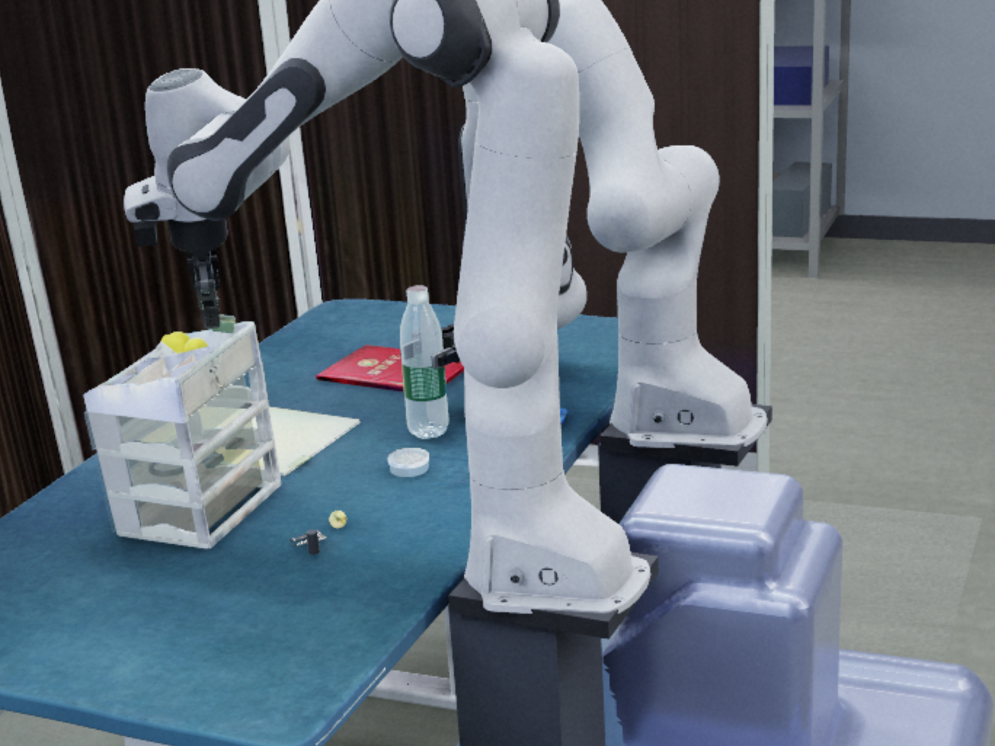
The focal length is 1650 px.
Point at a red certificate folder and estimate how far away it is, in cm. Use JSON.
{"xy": [386, 371], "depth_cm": 269.4}
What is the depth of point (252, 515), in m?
2.26
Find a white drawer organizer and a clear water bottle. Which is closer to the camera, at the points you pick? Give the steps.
White drawer organizer: at (140, 470), depth ~ 217.2 cm
Clear water bottle: at (425, 380), depth ~ 239.6 cm
Compare the depths: 217.2 < 239.6
Closer to the camera: white drawer organizer
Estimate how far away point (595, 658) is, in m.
2.07
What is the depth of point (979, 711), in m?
2.34
